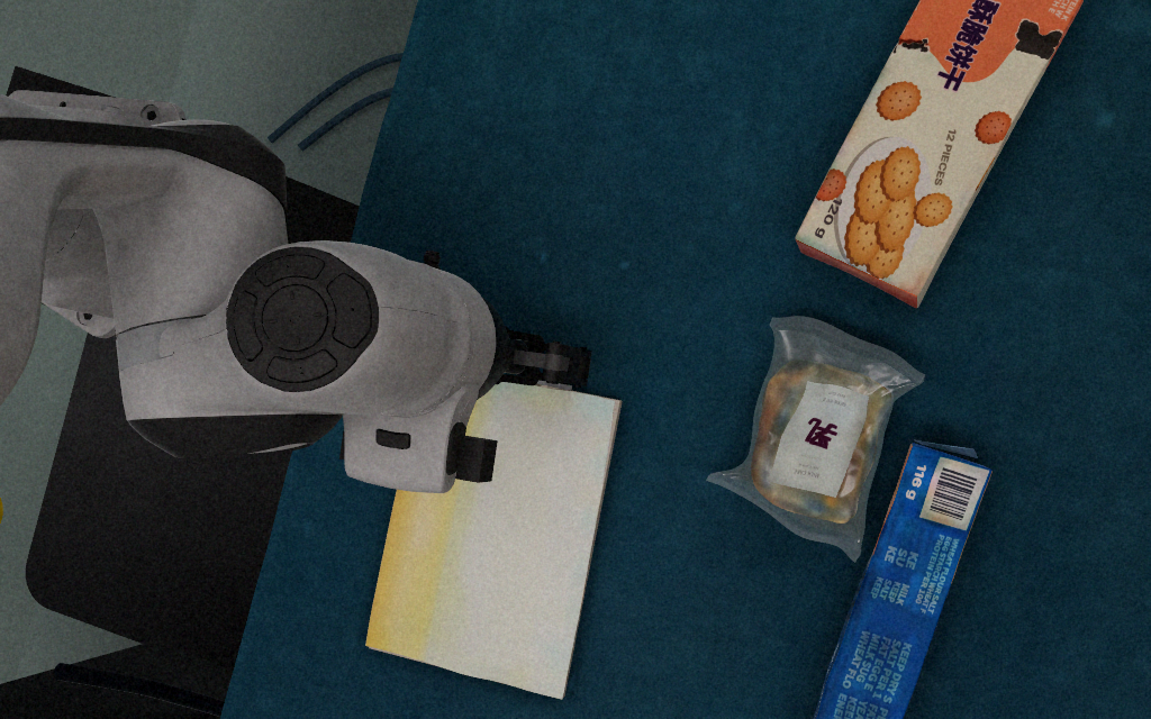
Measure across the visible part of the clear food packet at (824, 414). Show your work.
True span ≈ 13.2 cm
Edges: (781, 523), (856, 337)
Span in the image = √((856 − 781)² + (523 − 337)²) = 201 px
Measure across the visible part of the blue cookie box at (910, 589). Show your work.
True span ≈ 5.3 cm
Edges: (863, 572), (945, 602)
Span in the image = √((945 − 863)² + (602 − 572)²) = 87 px
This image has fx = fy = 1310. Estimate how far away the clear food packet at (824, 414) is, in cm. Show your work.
Distance from the camera = focal length × true span ÷ span in the image = 1310 × 13.2 ÷ 201 = 86.0 cm
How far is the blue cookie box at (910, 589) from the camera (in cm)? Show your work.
Distance from the camera = focal length × true span ÷ span in the image = 1310 × 5.3 ÷ 87 = 79.8 cm
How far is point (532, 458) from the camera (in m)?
0.923
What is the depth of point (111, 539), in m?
1.695
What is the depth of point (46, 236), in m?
0.535
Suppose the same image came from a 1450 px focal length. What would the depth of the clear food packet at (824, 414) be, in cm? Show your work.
Distance from the camera = focal length × true span ÷ span in the image = 1450 × 13.2 ÷ 201 = 95.2 cm
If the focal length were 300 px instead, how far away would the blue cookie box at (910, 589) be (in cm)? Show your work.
Distance from the camera = focal length × true span ÷ span in the image = 300 × 5.3 ÷ 87 = 18.3 cm
